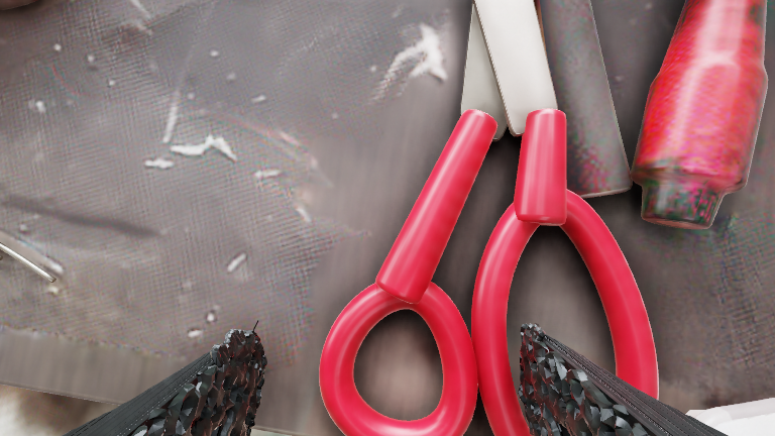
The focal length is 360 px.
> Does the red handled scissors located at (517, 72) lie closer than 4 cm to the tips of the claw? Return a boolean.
False
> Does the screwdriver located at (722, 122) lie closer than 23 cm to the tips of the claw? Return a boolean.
True
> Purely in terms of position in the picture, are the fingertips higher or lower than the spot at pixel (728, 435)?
Higher
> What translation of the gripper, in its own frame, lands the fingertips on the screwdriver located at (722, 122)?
Right 7.5 cm, then up 5.6 cm, then forward 1.1 cm
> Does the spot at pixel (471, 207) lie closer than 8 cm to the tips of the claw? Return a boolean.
True
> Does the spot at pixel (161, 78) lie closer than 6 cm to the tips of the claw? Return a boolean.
False
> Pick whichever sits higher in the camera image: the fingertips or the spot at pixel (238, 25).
The spot at pixel (238, 25)
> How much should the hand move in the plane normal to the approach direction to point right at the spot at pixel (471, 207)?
Right 2.4 cm, then up 3.0 cm
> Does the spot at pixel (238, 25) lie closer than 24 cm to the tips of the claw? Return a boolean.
True
